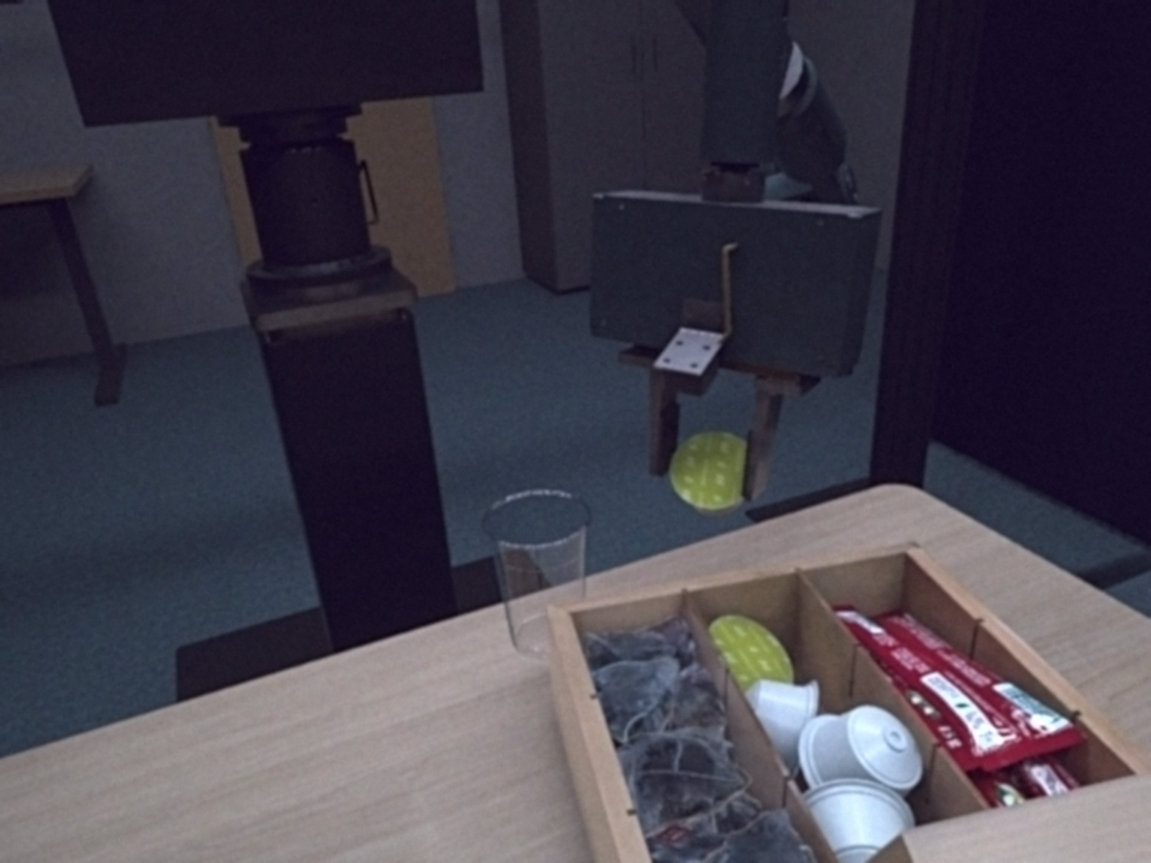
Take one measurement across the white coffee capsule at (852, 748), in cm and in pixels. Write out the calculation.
True size ~ 5.2 cm
Opposite edges: (799, 743), (919, 755)
Size in pixels = sqrt((919 - 799)**2 + (755 - 743)**2) = 121 px
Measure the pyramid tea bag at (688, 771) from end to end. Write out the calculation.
True size ~ 4.5 cm
Opposite edges: (631, 788), (728, 760)
Size in pixels = sqrt((728 - 631)**2 + (788 - 760)**2) = 101 px
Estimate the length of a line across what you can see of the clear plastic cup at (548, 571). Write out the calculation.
True size ~ 5.6 cm
Opposite edges: (500, 584), (585, 562)
Size in pixels = sqrt((585 - 500)**2 + (584 - 562)**2) = 88 px
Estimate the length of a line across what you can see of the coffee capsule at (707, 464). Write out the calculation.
True size ~ 5.2 cm
Opposite edges: (706, 513), (708, 431)
Size in pixels = sqrt((708 - 706)**2 + (513 - 431)**2) = 82 px
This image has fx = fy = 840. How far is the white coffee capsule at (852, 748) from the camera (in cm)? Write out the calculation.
Distance from the camera = focal length * true size / size in pixels = 840 * 5.2 / 121 = 36.1 cm
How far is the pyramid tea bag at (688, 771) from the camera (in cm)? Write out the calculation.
Distance from the camera = focal length * true size / size in pixels = 840 * 4.5 / 101 = 37.4 cm
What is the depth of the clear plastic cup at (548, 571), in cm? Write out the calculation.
Distance from the camera = focal length * true size / size in pixels = 840 * 5.6 / 88 = 53.5 cm
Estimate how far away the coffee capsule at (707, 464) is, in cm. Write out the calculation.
Distance from the camera = focal length * true size / size in pixels = 840 * 5.2 / 82 = 53.3 cm
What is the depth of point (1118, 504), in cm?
176.8
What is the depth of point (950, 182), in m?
1.485
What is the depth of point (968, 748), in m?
0.375
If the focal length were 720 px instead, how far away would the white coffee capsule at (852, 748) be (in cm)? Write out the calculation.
Distance from the camera = focal length * true size / size in pixels = 720 * 5.2 / 121 = 30.9 cm
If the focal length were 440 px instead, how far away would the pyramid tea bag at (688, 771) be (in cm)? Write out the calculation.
Distance from the camera = focal length * true size / size in pixels = 440 * 4.5 / 101 = 19.6 cm
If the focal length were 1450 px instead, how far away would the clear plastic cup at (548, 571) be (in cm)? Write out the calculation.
Distance from the camera = focal length * true size / size in pixels = 1450 * 5.6 / 88 = 92.3 cm
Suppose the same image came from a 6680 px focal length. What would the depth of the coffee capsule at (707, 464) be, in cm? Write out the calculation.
Distance from the camera = focal length * true size / size in pixels = 6680 * 5.2 / 82 = 423.6 cm
